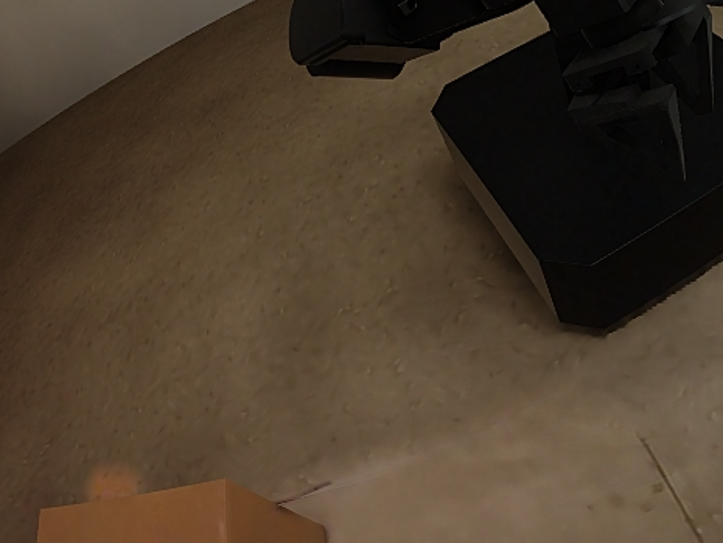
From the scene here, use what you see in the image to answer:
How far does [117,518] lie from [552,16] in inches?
38.33

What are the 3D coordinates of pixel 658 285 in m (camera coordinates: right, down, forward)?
(0.530, 0.034, 0.999)

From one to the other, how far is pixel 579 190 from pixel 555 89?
0.285 meters

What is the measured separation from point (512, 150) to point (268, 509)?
2.547 ft

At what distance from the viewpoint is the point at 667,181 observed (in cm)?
36.0

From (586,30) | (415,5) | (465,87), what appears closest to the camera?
(586,30)

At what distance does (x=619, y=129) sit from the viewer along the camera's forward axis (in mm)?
354

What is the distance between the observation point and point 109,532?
0.904 meters

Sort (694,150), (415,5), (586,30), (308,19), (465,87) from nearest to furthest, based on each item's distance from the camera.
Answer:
(586,30), (415,5), (308,19), (694,150), (465,87)

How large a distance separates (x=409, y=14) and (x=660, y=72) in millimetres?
201

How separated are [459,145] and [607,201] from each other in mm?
338

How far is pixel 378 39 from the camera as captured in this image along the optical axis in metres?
0.476

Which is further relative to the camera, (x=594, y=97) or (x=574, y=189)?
(x=574, y=189)

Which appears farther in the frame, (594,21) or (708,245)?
(708,245)

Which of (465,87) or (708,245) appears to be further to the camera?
(465,87)

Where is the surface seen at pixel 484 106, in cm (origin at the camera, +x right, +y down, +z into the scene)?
(25.2, -34.0, 120.1)

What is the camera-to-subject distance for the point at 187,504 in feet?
2.875

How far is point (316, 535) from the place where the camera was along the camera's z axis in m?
1.059

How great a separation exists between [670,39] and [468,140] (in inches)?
33.53

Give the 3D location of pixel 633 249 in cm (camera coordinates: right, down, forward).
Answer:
(43.0, -2.9, 89.4)

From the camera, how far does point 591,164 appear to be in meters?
0.997

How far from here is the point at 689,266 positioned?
0.993 metres

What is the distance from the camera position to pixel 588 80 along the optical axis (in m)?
0.335
